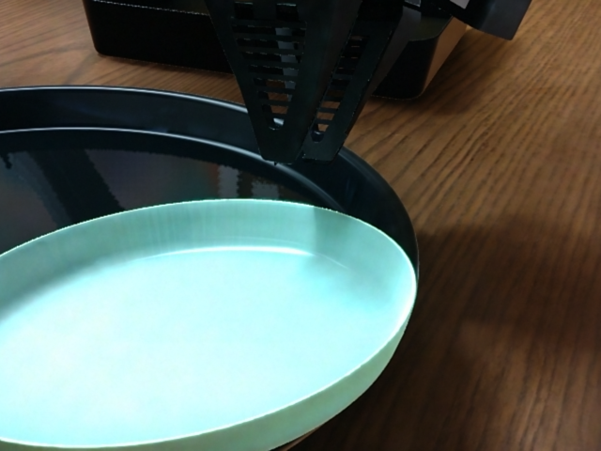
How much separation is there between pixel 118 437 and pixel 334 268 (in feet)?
0.43

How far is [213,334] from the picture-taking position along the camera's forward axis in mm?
359

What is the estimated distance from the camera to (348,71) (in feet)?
2.05

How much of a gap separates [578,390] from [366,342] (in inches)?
3.48

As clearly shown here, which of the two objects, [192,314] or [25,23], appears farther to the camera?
[25,23]

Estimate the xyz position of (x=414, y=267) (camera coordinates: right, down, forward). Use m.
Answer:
(0.048, 0.018, 0.393)

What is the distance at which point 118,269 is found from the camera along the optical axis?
422 mm

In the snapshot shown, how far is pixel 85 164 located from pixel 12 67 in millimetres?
185

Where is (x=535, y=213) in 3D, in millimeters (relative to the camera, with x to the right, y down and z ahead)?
(123, -6, 488)

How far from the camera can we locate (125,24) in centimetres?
66.5

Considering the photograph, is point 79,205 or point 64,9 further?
point 64,9

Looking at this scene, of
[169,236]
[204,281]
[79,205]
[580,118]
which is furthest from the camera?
[580,118]

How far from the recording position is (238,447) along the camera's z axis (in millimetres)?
277

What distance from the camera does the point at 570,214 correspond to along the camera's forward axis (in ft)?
1.60

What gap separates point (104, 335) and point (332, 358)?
3.68 inches

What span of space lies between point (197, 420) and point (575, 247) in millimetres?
232

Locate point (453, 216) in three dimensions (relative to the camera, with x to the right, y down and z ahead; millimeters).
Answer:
(79, -5, 484)

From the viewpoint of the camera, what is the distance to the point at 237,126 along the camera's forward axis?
21.43 inches

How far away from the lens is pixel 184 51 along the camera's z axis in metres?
0.66

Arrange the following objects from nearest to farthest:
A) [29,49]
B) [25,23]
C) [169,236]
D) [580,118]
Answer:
[169,236]
[580,118]
[29,49]
[25,23]

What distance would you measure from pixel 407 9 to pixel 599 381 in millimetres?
176

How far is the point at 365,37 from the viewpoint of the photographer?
0.41 meters
